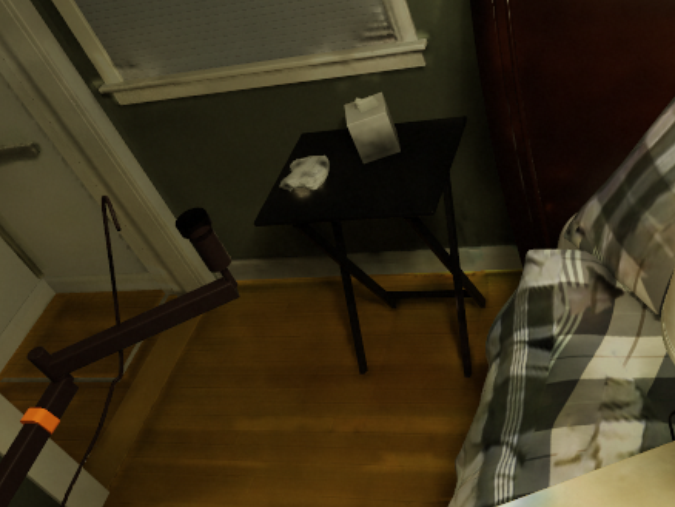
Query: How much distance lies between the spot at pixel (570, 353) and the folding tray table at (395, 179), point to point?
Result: around 0.83 meters
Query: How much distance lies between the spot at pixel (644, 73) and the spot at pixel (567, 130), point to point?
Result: around 0.21 meters
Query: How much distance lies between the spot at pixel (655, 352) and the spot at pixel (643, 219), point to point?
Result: around 0.26 meters
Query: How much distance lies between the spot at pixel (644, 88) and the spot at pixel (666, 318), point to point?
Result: around 1.16 meters
